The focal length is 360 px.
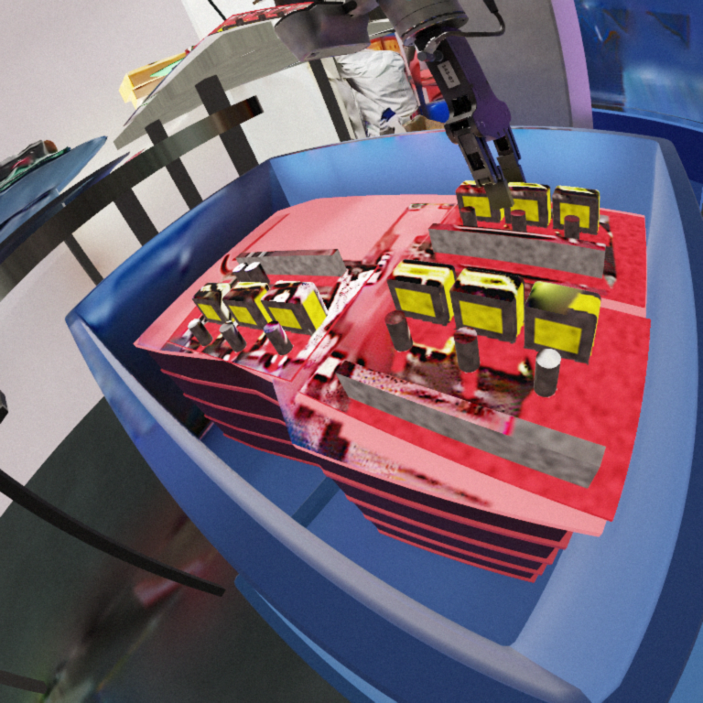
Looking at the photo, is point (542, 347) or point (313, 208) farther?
point (313, 208)

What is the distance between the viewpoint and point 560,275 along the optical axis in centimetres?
21.1

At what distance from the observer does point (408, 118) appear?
4.703 feet

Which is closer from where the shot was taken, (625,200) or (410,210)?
(625,200)

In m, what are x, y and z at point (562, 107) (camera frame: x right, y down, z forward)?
(0.266, -0.307, 0.329)

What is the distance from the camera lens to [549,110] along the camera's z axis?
343mm

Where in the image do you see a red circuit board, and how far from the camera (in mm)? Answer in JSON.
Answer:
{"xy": [285, 291], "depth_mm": 246}

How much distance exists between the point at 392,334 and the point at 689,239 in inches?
6.51

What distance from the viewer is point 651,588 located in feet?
0.157

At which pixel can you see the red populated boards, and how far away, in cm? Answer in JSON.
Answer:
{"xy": [449, 514], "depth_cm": 18.1}

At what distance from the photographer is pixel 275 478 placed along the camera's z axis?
40.7cm

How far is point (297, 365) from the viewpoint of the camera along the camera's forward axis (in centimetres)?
23.4

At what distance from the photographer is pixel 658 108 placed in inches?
16.93

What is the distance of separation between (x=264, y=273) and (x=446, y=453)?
9.30 inches

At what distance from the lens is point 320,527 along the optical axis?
346 mm

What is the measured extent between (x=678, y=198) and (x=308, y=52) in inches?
10.76

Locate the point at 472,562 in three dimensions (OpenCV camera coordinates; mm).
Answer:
(107, 185, 269)

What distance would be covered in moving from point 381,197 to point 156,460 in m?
0.375
